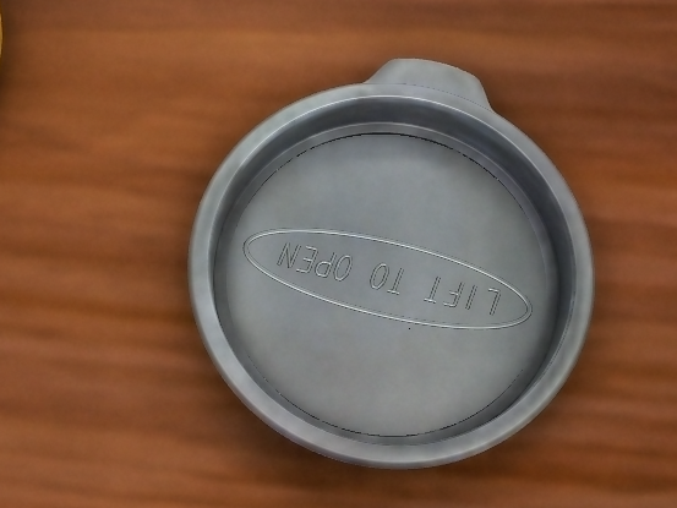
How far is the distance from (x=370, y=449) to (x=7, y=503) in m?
0.058

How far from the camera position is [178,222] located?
0.189 metres

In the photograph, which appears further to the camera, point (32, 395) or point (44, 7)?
point (44, 7)

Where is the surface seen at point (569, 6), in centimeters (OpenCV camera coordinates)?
(4.3, -4.6, 21.0)

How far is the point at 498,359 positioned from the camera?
7.16 inches

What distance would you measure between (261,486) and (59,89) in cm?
8.0

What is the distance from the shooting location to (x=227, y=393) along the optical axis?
0.585ft

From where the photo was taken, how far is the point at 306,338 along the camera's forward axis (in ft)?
0.592

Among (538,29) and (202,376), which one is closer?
(202,376)

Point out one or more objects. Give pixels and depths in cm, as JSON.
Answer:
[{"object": "grey lid", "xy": [459, 327], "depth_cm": 18.3}]

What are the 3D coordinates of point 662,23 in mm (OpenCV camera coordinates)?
(60, -42, 210)

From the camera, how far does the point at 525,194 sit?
192 mm

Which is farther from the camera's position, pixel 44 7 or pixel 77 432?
pixel 44 7

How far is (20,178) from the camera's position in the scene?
0.622 ft

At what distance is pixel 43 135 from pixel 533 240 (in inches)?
3.46

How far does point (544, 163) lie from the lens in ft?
0.612

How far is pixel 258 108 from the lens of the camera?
198 mm
